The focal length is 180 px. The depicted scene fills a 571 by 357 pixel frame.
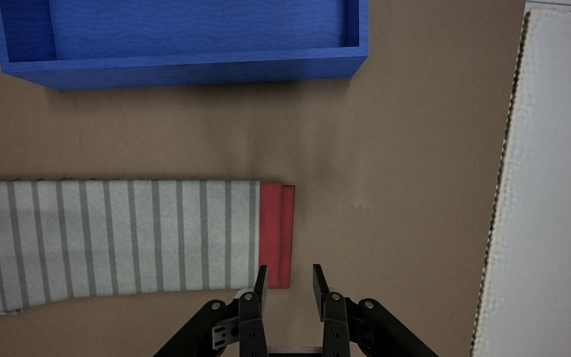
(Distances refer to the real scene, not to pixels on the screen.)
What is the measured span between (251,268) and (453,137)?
267 mm

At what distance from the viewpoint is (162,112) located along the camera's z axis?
0.197 meters

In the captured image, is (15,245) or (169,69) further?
(15,245)

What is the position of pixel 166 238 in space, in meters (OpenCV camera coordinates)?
(-0.132, 0.066, 0.198)

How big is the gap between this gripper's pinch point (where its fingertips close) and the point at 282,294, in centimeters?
7.6

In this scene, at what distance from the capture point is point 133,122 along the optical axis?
198mm

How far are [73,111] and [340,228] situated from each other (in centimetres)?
32.3

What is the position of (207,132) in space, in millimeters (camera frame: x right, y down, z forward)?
(-86, -51, 198)

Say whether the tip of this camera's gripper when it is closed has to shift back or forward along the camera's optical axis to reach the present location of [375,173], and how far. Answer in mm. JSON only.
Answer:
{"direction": "forward", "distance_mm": 42}

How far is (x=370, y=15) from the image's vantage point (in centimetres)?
18.9

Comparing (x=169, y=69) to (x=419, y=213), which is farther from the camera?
(x=419, y=213)

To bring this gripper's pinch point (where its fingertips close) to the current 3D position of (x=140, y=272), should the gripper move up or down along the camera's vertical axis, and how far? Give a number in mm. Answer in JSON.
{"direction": "down", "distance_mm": 21}

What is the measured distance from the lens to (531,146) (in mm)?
202

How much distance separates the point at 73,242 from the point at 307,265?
0.263m

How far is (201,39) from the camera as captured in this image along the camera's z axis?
186mm

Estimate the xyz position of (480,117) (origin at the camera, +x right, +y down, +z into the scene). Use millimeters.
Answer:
(214, -67, 197)

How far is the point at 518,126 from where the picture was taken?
0.200m

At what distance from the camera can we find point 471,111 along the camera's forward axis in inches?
7.73

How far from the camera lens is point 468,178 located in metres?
0.202

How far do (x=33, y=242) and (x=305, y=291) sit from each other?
0.311 metres

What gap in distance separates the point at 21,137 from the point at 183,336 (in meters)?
0.294

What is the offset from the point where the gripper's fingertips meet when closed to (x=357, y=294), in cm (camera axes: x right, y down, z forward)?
(8.2, 5.4, 5.4)

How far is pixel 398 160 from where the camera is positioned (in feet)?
0.659

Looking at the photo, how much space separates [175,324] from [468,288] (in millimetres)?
354
